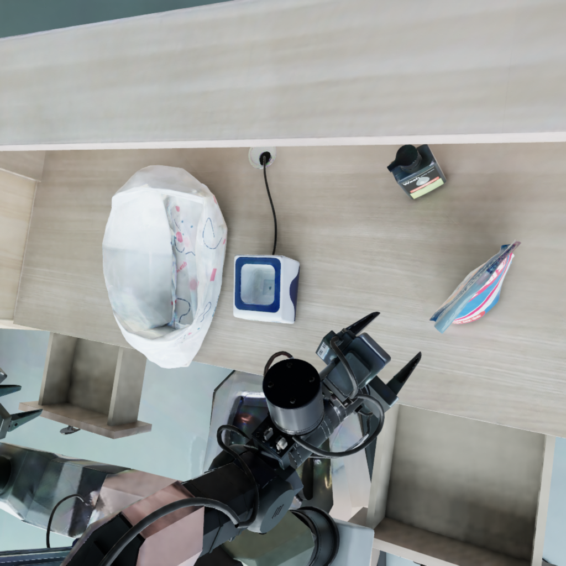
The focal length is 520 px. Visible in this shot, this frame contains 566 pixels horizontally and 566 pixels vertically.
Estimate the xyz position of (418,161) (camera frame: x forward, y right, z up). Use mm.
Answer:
(720, 186, 167)

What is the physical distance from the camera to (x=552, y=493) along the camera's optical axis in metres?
1.35

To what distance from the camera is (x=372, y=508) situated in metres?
0.87

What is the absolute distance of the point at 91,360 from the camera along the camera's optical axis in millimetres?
1274

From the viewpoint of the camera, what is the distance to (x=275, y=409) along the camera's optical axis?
499 millimetres

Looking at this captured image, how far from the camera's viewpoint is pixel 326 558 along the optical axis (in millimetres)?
741

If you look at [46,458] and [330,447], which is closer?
[46,458]

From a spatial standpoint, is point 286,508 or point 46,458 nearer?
point 286,508

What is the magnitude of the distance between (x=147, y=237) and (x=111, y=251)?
7.6 cm

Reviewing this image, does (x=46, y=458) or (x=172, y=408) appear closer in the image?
(x=46, y=458)

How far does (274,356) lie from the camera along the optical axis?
0.58 m

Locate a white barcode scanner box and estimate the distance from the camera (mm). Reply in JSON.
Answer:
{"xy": [258, 288], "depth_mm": 877}

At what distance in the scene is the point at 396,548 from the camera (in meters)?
0.82

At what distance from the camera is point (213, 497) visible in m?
0.47

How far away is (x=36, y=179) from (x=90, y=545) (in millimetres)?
1018

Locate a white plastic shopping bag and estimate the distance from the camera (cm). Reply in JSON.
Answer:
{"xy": [149, 267], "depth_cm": 101.6}

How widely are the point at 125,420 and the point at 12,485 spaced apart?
0.24 m

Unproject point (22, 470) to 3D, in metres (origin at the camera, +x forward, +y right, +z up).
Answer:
(1.038, -0.516, -0.370)

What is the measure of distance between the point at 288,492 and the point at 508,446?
506 mm
